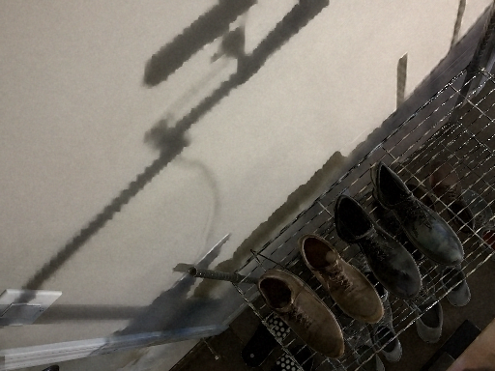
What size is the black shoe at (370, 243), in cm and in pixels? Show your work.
Actual span ≈ 29.5 cm
Edge pixels: (332, 205), (419, 292)
Span in the image = √((419 - 332)² + (292 - 205)²) = 123 px
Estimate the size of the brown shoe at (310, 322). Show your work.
Actual span ≈ 28.1 cm
Edge pixels: (265, 270), (340, 356)
Span in the image = √((340 - 265)² + (356 - 270)²) = 114 px
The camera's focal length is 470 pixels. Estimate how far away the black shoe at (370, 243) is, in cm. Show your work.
Distance = focal length × actual span / span in the image = 470 × 29.5 / 123 = 112.7 cm
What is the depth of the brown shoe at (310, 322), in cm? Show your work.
Distance = focal length × actual span / span in the image = 470 × 28.1 / 114 = 115.9 cm
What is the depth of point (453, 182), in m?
1.586
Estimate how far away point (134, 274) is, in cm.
96.1
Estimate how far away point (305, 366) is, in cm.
176.8
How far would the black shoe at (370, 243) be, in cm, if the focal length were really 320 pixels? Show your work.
Distance = focal length × actual span / span in the image = 320 × 29.5 / 123 = 76.7 cm
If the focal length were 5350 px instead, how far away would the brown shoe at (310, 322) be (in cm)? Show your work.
Distance = focal length × actual span / span in the image = 5350 × 28.1 / 114 = 1318.7 cm
